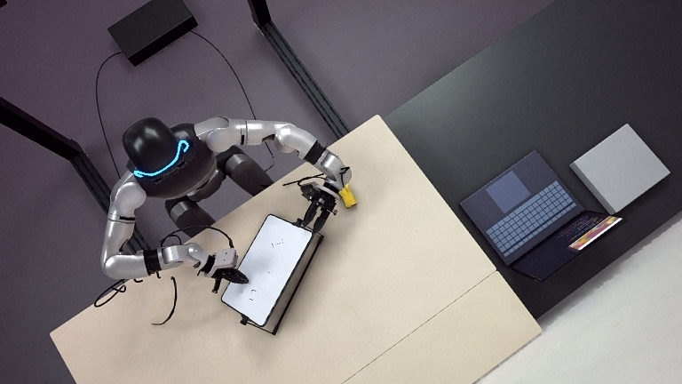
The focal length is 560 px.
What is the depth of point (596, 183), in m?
1.740
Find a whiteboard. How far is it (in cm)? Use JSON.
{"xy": [273, 239], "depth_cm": 160.6}
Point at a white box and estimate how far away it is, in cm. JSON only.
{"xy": [607, 170], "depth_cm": 174.9}
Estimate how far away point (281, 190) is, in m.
1.688
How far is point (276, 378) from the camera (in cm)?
156.7
